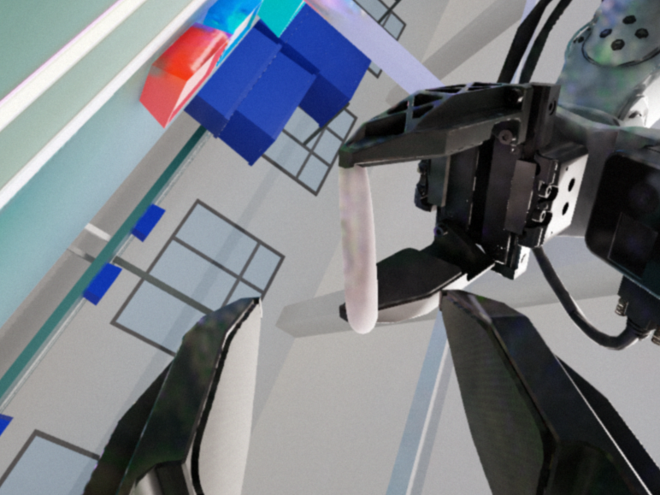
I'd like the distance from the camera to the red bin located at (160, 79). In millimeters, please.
688 mm.
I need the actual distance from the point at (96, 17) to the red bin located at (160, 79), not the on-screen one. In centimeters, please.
28.7 cm.
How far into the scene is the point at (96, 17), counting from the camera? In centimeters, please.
40.9 cm.
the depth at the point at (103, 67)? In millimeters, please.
510 mm.
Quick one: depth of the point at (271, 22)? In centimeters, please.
127.8 cm.
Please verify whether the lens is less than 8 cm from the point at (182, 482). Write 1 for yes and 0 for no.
1
